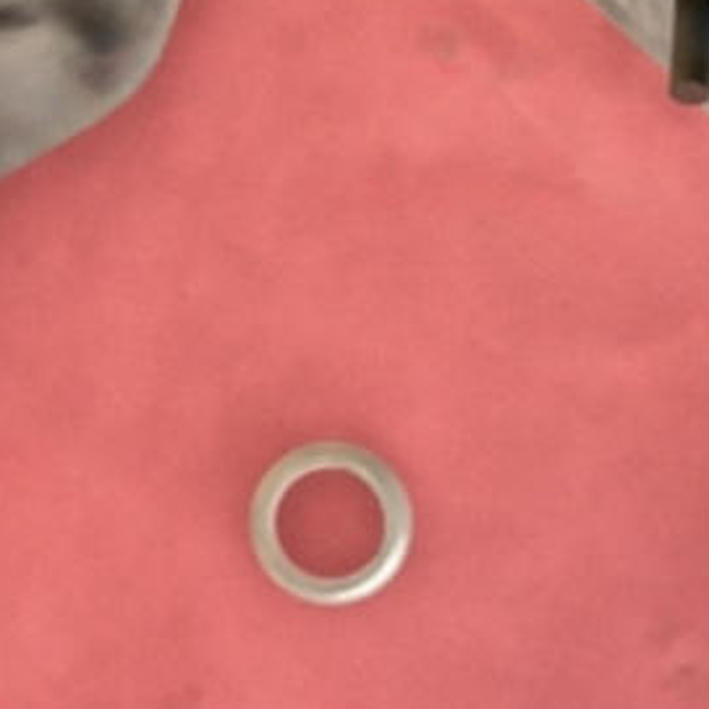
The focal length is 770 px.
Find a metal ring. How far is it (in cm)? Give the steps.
Position in the image: (270, 545)
Endpoints: (332, 442), (332, 604)
Size in pixels = 604 − 442 = 162 px
Actual size ≈ 3.7 cm
Distance = focal length × actual size ÷ size in pixels = 770 × 3.7 ÷ 162 = 17.6 cm
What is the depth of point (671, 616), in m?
0.184
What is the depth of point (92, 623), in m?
0.178
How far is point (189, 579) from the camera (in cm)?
18.0
